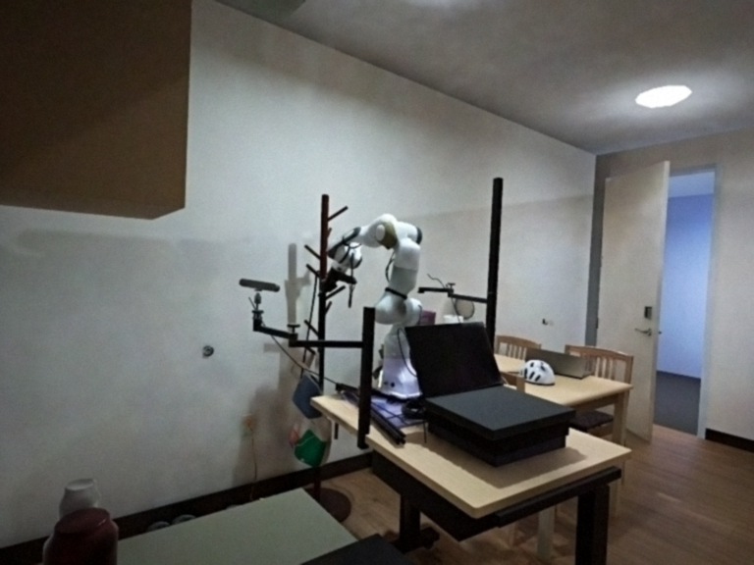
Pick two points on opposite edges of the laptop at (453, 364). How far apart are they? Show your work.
Actual size ~ 48.6 cm
Endpoints: (412, 325), (524, 431)
Size in the image = sqrt((524 - 412)**2 + (431 - 325)**2) = 154 px
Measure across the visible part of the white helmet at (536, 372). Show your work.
Actual size ~ 17.6 cm
Endpoints: (520, 370), (553, 374)
Size in the image = sqrt((553 - 520)**2 + (374 - 370)**2) = 33 px
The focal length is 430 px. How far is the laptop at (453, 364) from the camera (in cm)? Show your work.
Depth = focal length * actual size / size in the image = 430 * 48.6 / 154 = 135.7 cm
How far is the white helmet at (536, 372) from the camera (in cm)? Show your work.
Depth = focal length * actual size / size in the image = 430 * 17.6 / 33 = 229.3 cm
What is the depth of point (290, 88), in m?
2.504
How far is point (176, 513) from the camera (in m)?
2.233
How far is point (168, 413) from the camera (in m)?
2.193
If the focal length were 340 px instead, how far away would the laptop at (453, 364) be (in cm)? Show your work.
Depth = focal length * actual size / size in the image = 340 * 48.6 / 154 = 107.3 cm
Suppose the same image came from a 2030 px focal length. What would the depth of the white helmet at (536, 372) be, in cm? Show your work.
Depth = focal length * actual size / size in the image = 2030 * 17.6 / 33 = 1082.7 cm
